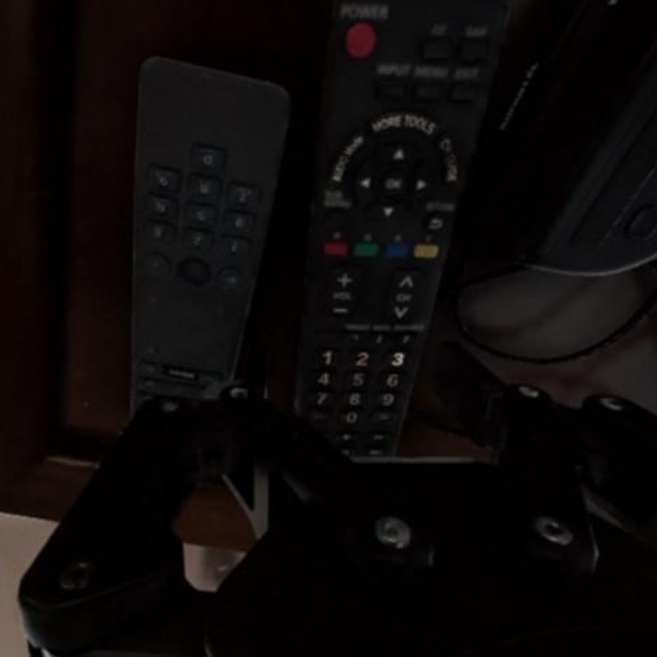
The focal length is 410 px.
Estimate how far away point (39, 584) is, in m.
0.06
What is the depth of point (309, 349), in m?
0.17
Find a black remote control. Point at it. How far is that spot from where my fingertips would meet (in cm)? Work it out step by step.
Where the fingertips would meet: at (347, 357), depth ~ 16.7 cm
Black remote control: at (396, 178), depth ~ 13.3 cm
Ahead = object depth - fingertip depth = 13.3 - 16.7 = -3.4 cm
Right of the fingertips ~ 0.9 cm
Down from the fingertips ~ -6.2 cm
Straight-line distance = sqrt(ahead**2 + right**2 + down**2) = sqrt((-3.4)**2 + 0.9**2 + (-6.2)**2) = 7.1 cm
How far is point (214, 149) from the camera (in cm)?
12.8
